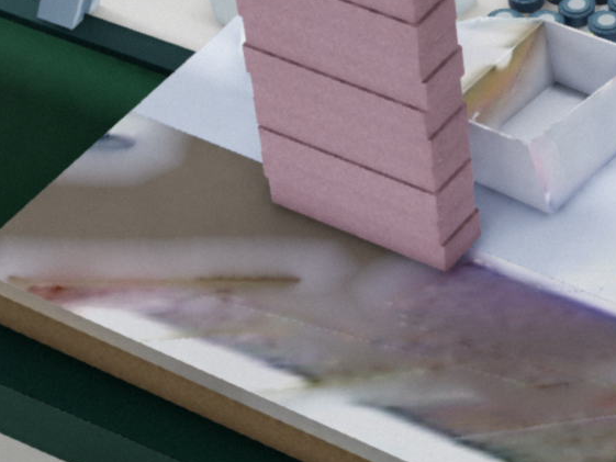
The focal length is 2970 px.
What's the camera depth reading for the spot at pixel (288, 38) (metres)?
Close to 1.96 m.
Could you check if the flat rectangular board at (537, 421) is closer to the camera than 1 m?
No
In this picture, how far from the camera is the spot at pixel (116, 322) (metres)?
The depth is 2.02 m.
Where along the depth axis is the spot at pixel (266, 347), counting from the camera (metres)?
1.98 m or so.
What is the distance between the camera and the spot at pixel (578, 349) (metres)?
Close to 1.95 m.
